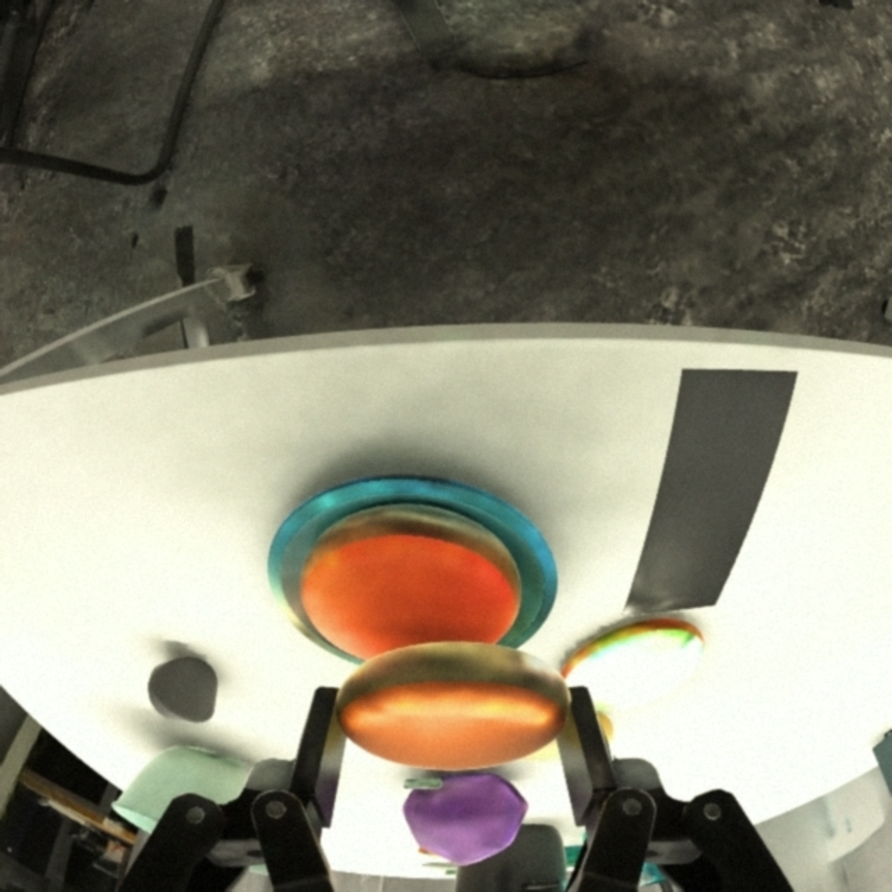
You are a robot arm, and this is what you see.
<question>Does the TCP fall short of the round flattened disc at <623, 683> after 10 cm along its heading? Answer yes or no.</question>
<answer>no</answer>
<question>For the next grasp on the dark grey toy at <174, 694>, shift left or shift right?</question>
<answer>left</answer>
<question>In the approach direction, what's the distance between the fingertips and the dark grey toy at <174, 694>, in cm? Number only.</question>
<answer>3.4</answer>
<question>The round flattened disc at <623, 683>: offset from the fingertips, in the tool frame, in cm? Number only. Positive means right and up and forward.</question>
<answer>8.0, -5.1, 4.5</answer>
